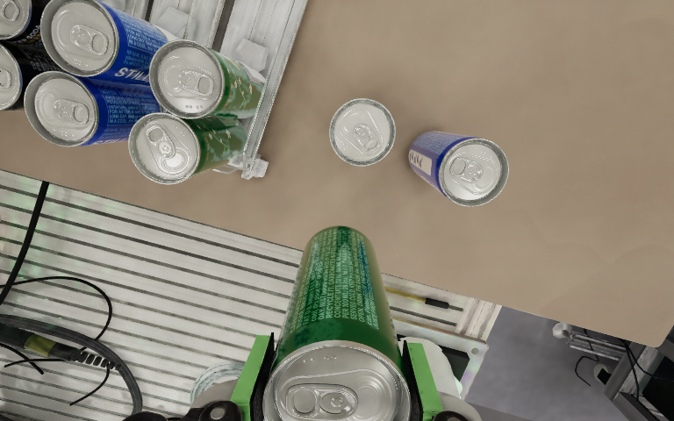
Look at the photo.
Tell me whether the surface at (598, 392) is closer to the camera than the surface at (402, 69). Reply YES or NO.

NO

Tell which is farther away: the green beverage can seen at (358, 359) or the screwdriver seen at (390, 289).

That would be the screwdriver.

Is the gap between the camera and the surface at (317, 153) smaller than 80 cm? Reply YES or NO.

YES

